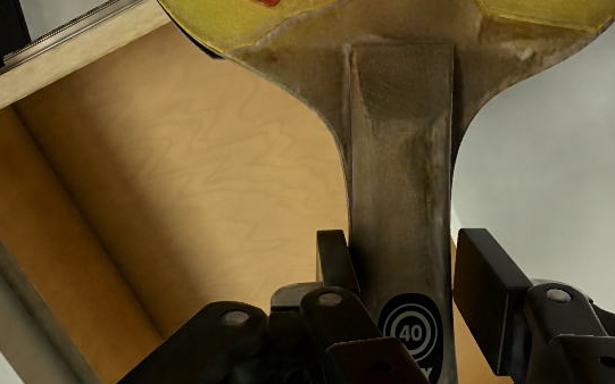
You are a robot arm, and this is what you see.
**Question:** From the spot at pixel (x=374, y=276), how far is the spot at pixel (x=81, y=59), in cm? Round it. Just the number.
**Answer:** 20

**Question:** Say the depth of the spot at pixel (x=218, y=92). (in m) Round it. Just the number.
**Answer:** 0.38

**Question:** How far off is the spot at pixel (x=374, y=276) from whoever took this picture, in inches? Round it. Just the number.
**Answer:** 6

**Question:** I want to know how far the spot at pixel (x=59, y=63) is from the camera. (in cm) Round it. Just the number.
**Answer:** 29

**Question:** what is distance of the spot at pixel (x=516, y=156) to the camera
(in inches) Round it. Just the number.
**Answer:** 9

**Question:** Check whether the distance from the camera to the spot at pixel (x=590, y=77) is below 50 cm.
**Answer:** Yep

